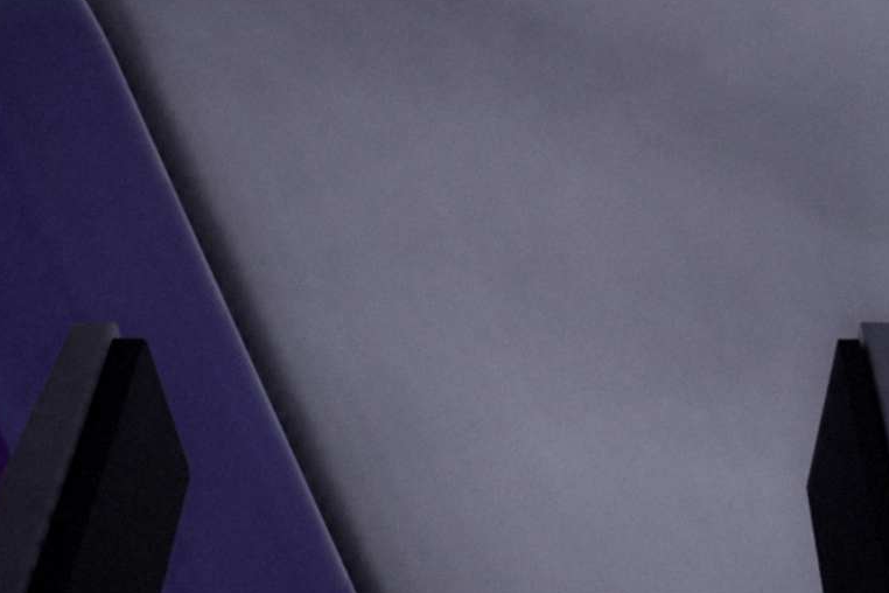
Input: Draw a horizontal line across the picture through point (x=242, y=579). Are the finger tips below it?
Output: No.
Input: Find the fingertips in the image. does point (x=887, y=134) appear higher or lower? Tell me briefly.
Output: In the image, point (x=887, y=134) appears higher than the fingertips.
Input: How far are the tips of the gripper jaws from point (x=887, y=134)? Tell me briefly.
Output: Estimated at 5.8 centimetres.
